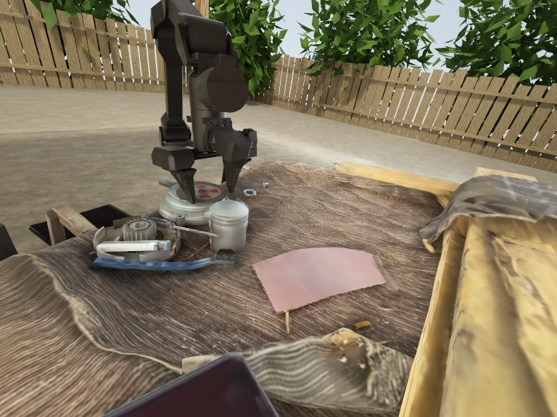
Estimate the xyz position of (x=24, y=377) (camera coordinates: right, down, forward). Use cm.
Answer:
(-17.1, 11.4, 16.2)

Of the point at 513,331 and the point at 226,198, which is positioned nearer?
the point at 513,331

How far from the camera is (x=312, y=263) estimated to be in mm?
354

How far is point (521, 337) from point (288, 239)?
306 millimetres

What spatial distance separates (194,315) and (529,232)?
0.427 meters

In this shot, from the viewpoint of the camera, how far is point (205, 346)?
228 mm

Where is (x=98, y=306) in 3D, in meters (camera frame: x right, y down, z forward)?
(-0.169, 0.092, 0.225)

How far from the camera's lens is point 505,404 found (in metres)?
0.127

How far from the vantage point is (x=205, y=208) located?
17.99 inches

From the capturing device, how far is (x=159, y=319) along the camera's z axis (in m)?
0.254

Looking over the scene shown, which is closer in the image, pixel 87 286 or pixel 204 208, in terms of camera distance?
pixel 87 286

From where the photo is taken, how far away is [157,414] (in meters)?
0.134

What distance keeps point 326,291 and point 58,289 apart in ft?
0.925

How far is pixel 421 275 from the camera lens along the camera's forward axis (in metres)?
0.352

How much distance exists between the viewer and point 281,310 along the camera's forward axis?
0.269 m

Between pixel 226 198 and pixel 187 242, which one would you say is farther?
pixel 226 198

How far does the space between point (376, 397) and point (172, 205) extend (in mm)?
416
